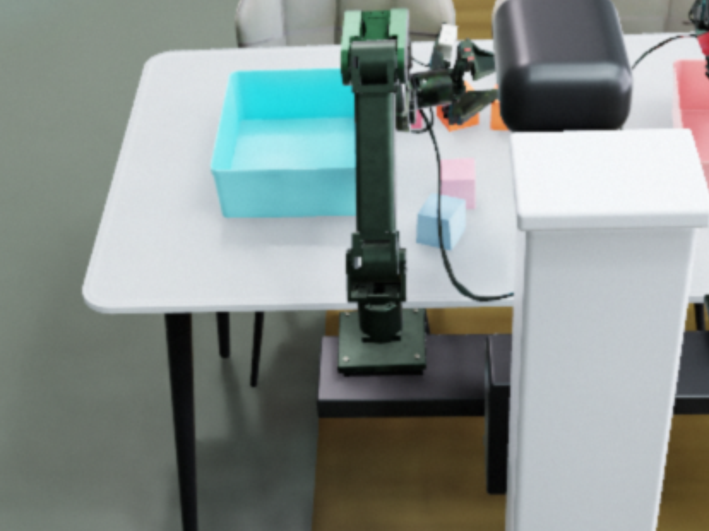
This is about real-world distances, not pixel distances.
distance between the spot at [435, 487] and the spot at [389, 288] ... 1.04 meters
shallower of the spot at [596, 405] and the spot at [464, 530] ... the spot at [596, 405]
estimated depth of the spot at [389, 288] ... 1.89 meters
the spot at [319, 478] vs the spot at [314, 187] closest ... the spot at [314, 187]
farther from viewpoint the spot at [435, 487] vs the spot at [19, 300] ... the spot at [19, 300]
